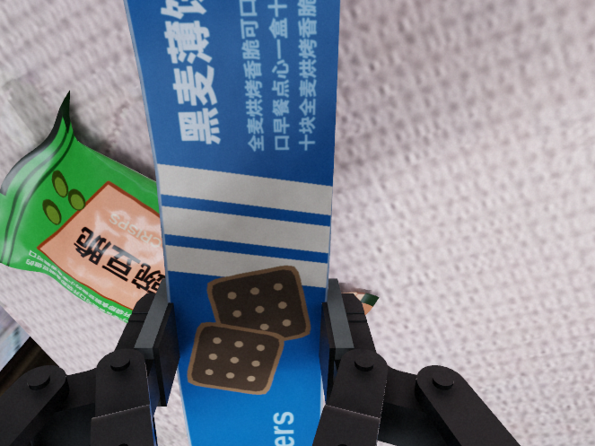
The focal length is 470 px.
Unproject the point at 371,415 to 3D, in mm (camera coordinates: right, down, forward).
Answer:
(16, 43, 107)

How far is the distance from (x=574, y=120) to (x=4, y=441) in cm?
22.9

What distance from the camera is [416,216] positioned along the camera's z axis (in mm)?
243

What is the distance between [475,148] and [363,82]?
5.9 centimetres

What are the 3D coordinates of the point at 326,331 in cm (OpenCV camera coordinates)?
(0.8, 3.1, 13.6)

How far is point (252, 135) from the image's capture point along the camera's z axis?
121 millimetres

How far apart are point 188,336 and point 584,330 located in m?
0.221

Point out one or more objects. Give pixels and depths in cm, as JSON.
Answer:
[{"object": "blue cracker box", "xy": [225, 12], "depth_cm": 10.7}]

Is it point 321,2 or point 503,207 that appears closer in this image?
point 321,2

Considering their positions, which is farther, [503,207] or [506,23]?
[503,207]

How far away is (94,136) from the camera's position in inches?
9.76

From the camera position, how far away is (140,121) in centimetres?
23.9

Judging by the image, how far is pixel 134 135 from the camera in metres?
0.244

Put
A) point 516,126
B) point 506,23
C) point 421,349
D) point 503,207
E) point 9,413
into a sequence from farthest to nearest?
1. point 421,349
2. point 503,207
3. point 516,126
4. point 506,23
5. point 9,413

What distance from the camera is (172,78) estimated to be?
11.4 cm

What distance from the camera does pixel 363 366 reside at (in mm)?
119

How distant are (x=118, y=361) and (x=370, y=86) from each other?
156 millimetres

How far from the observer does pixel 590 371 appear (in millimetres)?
276
